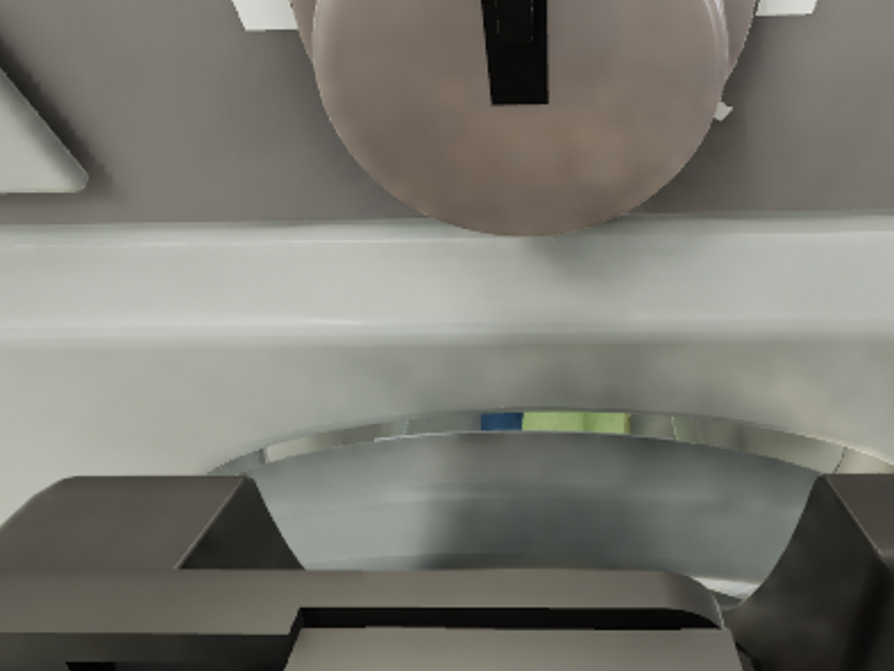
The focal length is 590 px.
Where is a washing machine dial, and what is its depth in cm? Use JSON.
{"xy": [475, 21], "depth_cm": 5.0}
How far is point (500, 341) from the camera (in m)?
0.098
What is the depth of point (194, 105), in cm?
7.9
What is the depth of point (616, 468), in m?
0.126
